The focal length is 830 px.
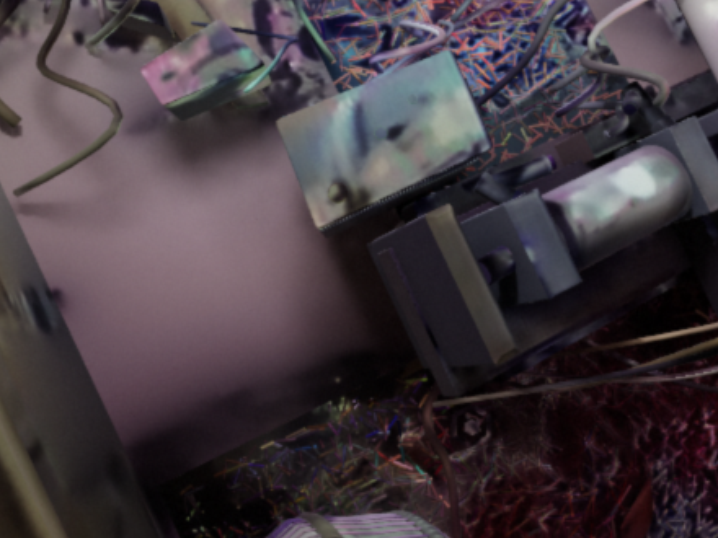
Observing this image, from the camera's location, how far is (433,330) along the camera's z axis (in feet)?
1.529

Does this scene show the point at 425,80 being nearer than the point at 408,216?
Yes

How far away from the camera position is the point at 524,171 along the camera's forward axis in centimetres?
45.1

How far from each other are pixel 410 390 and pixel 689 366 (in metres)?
0.207

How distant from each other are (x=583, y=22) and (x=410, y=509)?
1.311 ft

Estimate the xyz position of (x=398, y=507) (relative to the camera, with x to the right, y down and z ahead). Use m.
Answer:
(0.029, 0.176, 0.632)

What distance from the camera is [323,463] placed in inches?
24.94

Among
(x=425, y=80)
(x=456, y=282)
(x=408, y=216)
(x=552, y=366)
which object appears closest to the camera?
(x=456, y=282)

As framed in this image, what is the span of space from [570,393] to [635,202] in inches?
8.40

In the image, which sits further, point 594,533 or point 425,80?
point 594,533

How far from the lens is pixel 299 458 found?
63.4 cm

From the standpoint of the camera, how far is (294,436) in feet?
2.096

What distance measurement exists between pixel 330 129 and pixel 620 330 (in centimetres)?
28.9

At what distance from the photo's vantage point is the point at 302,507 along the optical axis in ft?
2.082

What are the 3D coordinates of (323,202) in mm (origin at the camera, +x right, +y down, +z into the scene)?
(-20, -38, 470)

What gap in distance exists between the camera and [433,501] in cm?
63.3

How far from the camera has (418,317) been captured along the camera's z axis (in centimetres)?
47.1
